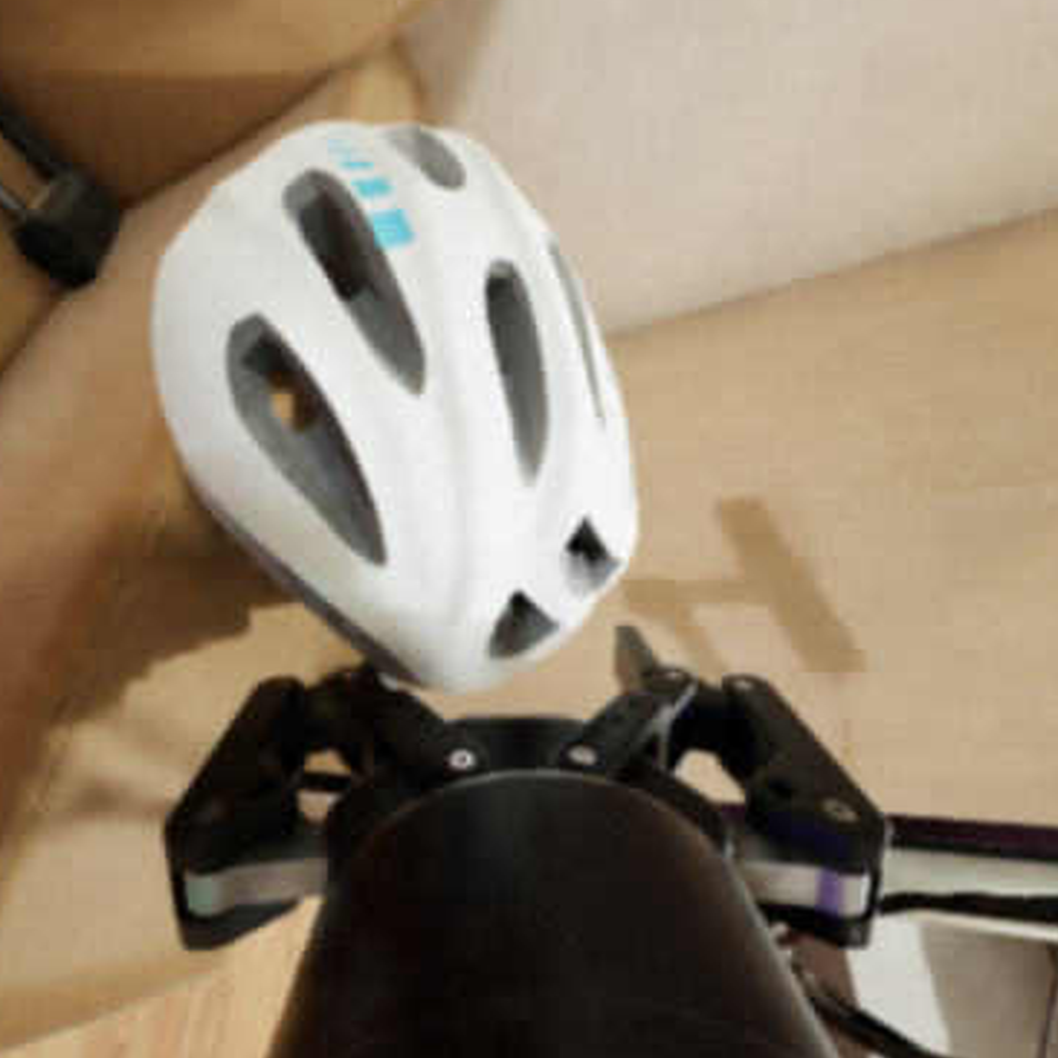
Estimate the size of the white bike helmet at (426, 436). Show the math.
True span ≈ 17.1 cm
Edge pixels: (238, 171), (570, 637)
Span in pixels = √((570 - 238)² + (637 - 171)²) = 572 px
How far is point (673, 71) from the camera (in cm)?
52.6
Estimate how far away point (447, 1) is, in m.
0.49
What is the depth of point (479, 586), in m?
0.12
